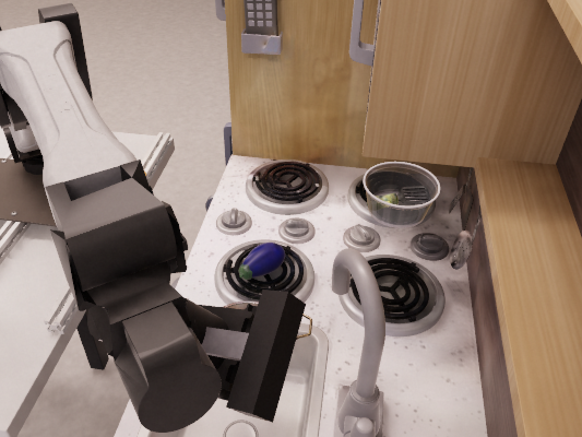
Depth-wise, the tap spout located at <375, 309> or the clear plastic tub located at <390, 182>: which comes first?
Answer:
the tap spout
Does the gap between the lens and the metal skimmer spoon located at <456, 249> exceed 1000 millimeters? Answer yes or no.
Answer:
no
What's the distance from my viewpoint to the stove knob located at <425, 243>?
Answer:
803 millimeters
What is the depth value of point <305, 229>?
Answer:
818 millimeters
depth from camera for the purple eggplant located at <275, 256>
Answer:
724 millimeters
Which of these two is further from the camera: point <405, 394>, point <525, 402>?
Answer:
point <405, 394>
The clear plastic tub located at <390, 182> to the metal skimmer spoon located at <456, 249>, how far?
Answer:
161 millimeters
